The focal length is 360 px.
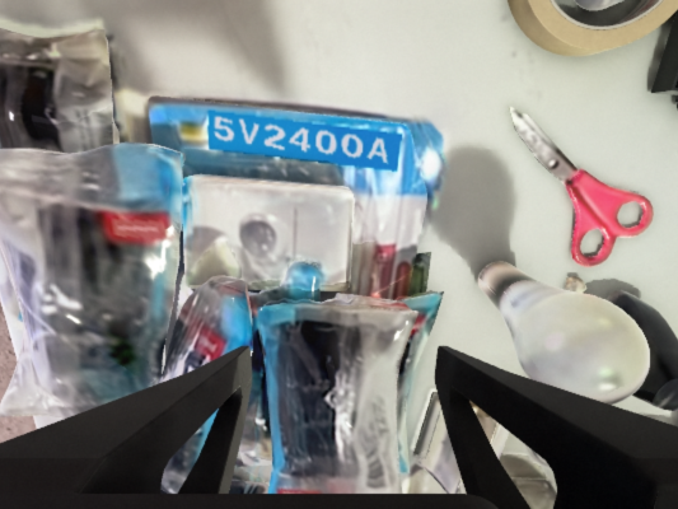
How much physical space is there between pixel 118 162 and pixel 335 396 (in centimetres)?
17.1

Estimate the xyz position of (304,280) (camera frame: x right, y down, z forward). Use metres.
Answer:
(-0.022, 0.016, 0.223)

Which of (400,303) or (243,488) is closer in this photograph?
(400,303)

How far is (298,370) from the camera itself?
0.208m

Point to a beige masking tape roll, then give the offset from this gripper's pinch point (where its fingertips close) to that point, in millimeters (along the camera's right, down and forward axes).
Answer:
(581, 36), offset (130, -155, 74)

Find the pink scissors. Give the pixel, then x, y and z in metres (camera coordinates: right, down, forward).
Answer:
(604,211), at (0.178, -0.029, 0.245)

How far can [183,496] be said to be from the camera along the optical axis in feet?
0.138

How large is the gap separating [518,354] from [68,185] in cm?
24.0

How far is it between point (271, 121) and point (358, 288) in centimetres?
12.6

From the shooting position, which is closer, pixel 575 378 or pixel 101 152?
pixel 575 378

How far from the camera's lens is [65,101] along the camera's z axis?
19.4 centimetres

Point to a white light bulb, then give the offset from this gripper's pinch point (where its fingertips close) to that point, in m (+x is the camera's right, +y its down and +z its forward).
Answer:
(576,353), offset (0.101, 0.005, 0.034)

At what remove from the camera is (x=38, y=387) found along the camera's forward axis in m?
0.212

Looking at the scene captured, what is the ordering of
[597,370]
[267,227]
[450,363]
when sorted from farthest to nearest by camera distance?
1. [267,227]
2. [597,370]
3. [450,363]

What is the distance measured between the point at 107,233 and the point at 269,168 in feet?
0.325

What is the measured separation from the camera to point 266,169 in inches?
9.04

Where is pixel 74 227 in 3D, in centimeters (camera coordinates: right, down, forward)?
(-13.2, -1.4, 17.4)

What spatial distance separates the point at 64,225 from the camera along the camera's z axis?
17.2 centimetres

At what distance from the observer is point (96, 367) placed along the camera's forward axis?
0.196 m

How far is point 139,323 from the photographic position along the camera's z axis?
0.203 m
